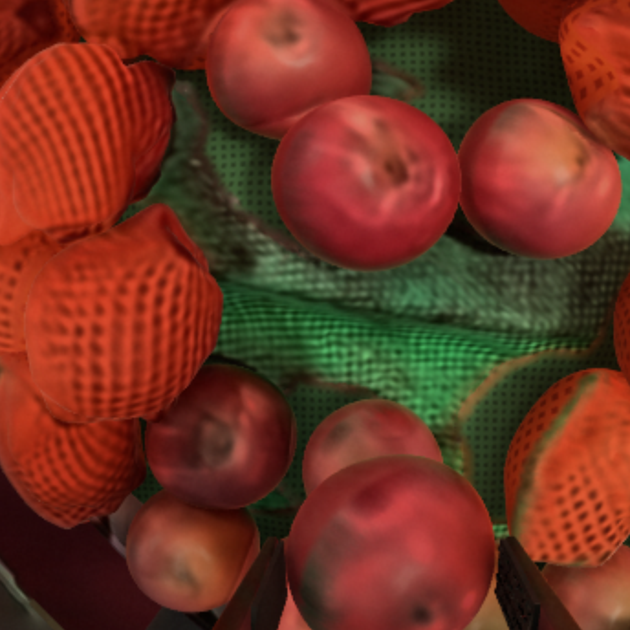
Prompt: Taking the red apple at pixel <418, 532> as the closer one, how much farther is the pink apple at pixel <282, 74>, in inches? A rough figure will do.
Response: 2 inches.

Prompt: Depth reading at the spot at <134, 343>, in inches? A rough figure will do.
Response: 9 inches.

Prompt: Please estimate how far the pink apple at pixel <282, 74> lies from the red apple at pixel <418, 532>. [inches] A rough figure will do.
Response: 7 inches.

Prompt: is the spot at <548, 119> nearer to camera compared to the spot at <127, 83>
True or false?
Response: True.

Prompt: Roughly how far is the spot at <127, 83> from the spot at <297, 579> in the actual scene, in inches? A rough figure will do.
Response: 9 inches.

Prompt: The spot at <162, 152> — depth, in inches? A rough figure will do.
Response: 10 inches.

